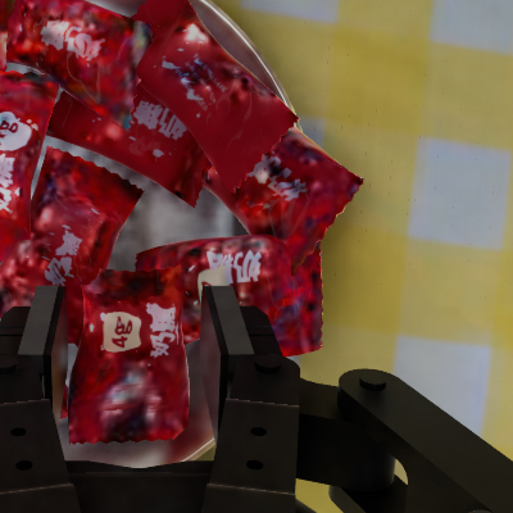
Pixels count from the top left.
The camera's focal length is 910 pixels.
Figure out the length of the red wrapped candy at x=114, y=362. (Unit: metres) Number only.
0.041
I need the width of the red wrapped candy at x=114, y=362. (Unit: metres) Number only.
0.027
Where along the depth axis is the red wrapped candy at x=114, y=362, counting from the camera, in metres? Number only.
0.213
